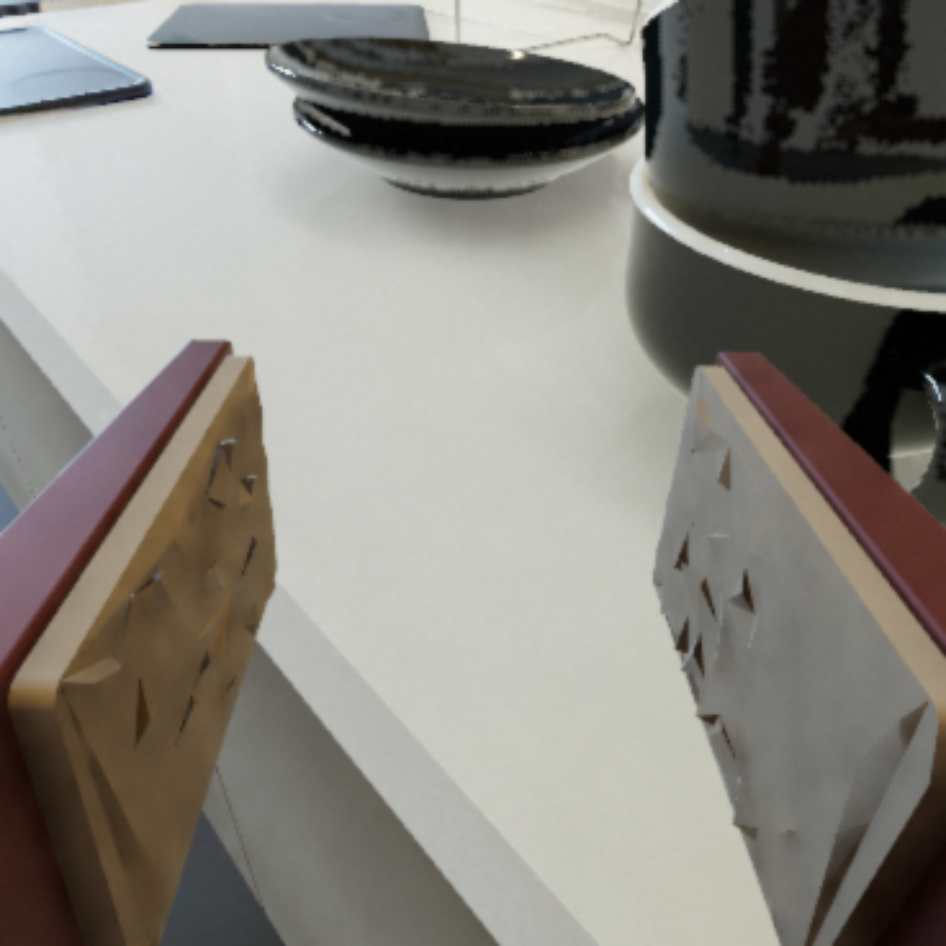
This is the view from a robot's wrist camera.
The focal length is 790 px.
What distance is the black saucer at <551, 98> from the robot's fingertips? Reply in plain English.
Straight-line range from the fingertips to the black saucer at <551, 98>: 34.1 cm.
Measure the sideways offset of the surface at <921, 101> from the jaws. Reply in plain English.
Measured left/right from the fingertips, the surface at <921, 101> sits 7.2 cm to the right.
I need to center on the surface at <939, 481>. Shift left or right? Reply in plain English.
For alignment with the surface at <939, 481>, the direction of travel is right.
